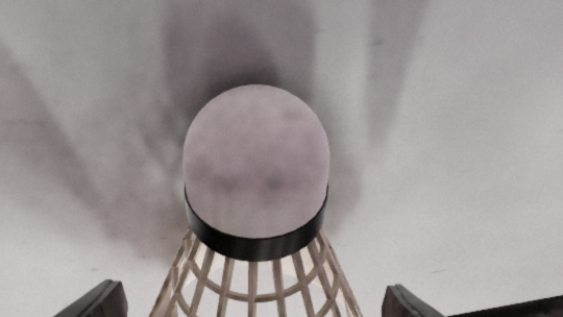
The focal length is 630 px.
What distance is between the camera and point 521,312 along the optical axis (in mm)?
284

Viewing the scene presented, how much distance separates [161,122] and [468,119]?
6.5 cm

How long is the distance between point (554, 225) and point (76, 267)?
14.1cm

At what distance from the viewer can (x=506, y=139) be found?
14.6cm

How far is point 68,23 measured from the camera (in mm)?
95

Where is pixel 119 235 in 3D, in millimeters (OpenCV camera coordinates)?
(-40, 19, 155)

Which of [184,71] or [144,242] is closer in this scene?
[184,71]

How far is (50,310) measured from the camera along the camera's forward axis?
0.617ft

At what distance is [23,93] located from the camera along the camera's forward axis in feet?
0.350

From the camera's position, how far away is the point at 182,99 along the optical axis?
11.5cm

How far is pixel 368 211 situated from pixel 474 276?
7.8 cm

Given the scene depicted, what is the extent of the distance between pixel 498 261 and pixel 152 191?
0.128 m

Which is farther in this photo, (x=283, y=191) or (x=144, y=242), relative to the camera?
(x=144, y=242)

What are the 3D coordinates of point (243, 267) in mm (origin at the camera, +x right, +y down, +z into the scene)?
(-11, 32, 184)

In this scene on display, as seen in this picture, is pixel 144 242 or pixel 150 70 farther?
pixel 144 242

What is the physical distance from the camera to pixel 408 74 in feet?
0.393

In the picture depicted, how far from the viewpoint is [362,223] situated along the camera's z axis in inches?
6.75
